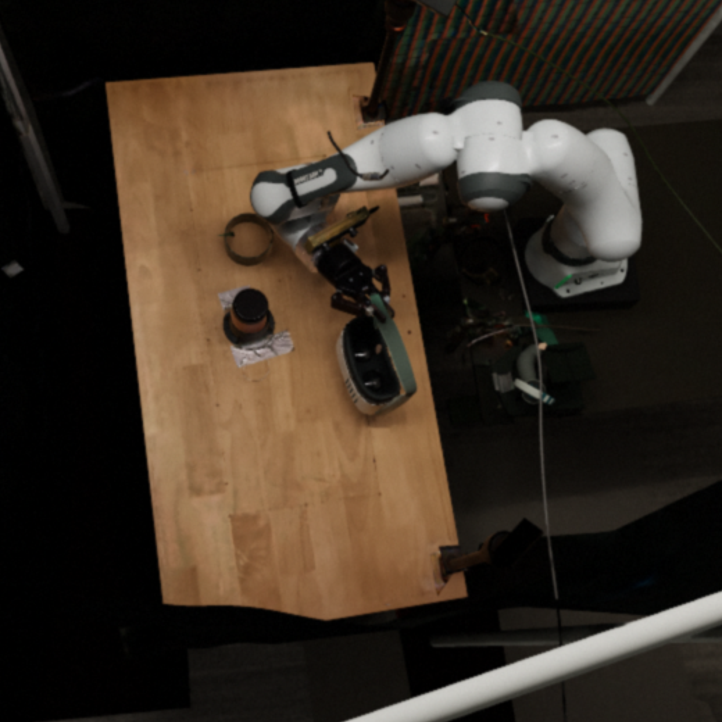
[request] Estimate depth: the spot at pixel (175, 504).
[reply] 2.14 meters
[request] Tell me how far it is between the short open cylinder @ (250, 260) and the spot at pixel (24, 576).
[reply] 0.82 meters
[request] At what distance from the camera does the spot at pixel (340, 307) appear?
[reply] 2.03 meters
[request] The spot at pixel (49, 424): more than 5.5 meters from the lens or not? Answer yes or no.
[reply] no
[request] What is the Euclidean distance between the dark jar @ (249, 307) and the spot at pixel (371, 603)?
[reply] 0.63 meters
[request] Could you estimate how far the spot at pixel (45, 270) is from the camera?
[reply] 2.65 meters
